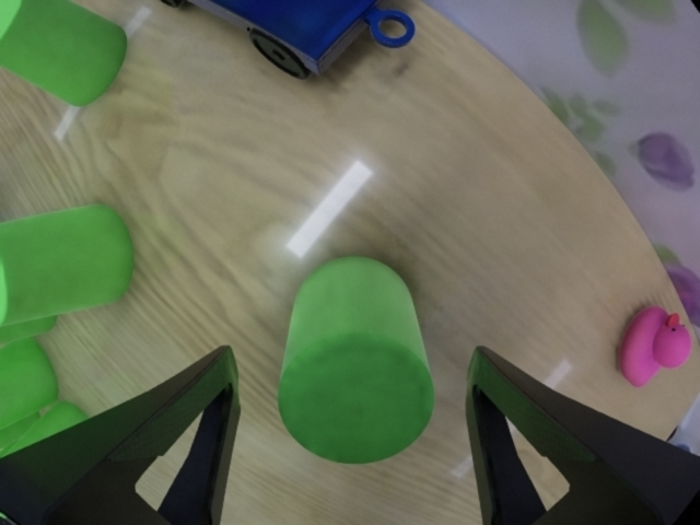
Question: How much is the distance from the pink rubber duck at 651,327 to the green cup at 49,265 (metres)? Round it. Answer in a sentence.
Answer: A straight line from the pink rubber duck at 651,327 to the green cup at 49,265 would be 0.32 m long.

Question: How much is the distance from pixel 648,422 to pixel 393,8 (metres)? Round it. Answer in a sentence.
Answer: A straight line from pixel 648,422 to pixel 393,8 would be 0.36 m long.

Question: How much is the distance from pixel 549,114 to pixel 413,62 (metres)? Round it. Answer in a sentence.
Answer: A straight line from pixel 549,114 to pixel 413,62 would be 0.08 m long.

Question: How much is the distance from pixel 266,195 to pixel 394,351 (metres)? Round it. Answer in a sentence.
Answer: A straight line from pixel 266,195 to pixel 394,351 would be 0.11 m long.

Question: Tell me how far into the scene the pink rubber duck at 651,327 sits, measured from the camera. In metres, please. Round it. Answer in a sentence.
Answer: The depth of the pink rubber duck at 651,327 is 0.15 m.

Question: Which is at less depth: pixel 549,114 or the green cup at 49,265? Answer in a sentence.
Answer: Comparing how far pixel 549,114 and the green cup at 49,265 are from the camera, the nearer is the green cup at 49,265.

